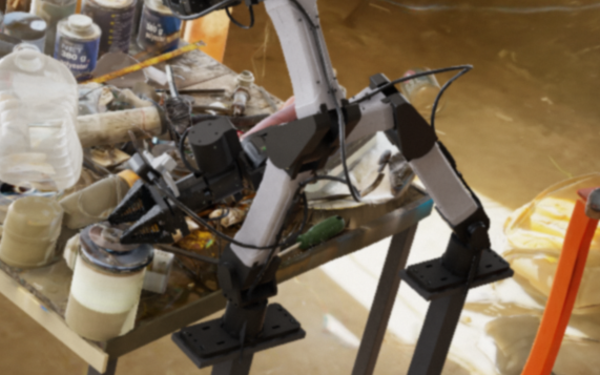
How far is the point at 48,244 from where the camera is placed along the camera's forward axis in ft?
9.036

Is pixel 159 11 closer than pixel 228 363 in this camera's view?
No

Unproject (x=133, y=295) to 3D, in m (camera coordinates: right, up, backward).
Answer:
(-0.254, -0.166, -2.630)

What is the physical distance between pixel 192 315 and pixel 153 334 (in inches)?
3.45

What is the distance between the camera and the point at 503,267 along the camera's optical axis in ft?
9.972

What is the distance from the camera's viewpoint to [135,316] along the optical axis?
267.5cm

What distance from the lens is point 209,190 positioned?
8.626 feet

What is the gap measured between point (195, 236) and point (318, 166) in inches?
18.81

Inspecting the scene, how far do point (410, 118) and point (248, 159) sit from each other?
0.868 ft

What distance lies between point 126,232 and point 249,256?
0.190 m

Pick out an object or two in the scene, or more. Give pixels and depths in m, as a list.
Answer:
- large clear water jug (41, 125): 2.800 m
- paint can (105, 319): 2.626 m
- green handled screwdriver (325, 227): 3.009 m

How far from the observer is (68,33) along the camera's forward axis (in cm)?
328.8

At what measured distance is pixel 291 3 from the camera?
2433 mm

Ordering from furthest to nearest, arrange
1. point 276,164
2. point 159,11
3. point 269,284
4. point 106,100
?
point 159,11, point 106,100, point 269,284, point 276,164

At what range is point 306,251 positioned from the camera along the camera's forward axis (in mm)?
2973

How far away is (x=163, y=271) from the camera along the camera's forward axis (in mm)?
2744

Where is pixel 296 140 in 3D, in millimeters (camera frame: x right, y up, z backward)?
(-5, 68, -2452)

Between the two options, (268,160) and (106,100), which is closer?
(268,160)
